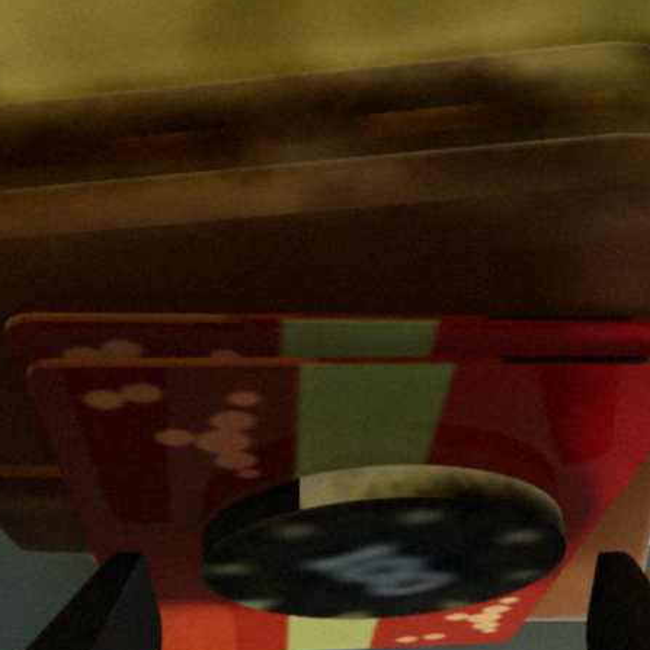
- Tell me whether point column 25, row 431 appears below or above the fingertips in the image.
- Above
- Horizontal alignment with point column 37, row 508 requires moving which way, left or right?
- Left
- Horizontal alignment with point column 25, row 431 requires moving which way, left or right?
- Left
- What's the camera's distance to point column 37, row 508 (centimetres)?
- Approx. 11.6 cm
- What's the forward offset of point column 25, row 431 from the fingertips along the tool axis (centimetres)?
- Approx. 0.5 cm
